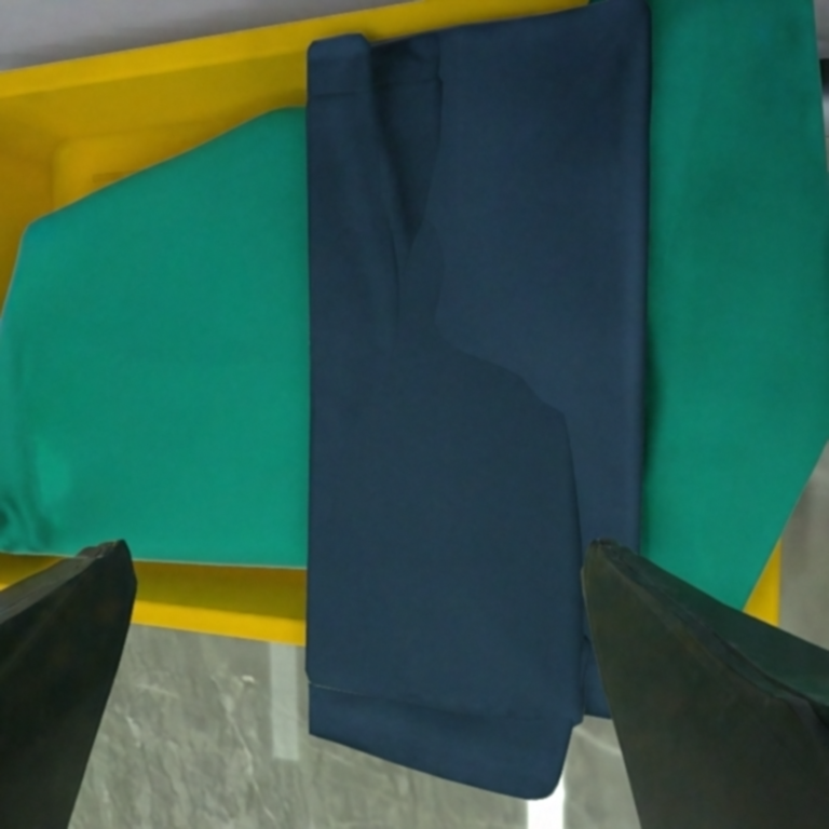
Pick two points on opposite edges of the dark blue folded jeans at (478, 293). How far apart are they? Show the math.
Real size ≈ 27.1 cm
Edge pixels: (477, 788), (479, 21)
Apparent size = √((479 - 477)² + (788 - 21)²) = 767 px
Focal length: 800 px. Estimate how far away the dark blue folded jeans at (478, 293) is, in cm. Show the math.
Depth = focal length × real size / apparent size = 800 × 27.1 / 767 = 28.3 cm
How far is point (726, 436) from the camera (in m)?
0.257
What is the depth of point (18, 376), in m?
0.375
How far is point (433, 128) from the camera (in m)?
0.290
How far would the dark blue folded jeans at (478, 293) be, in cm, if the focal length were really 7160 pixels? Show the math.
Depth = focal length × real size / apparent size = 7160 × 27.1 / 767 = 253.0 cm
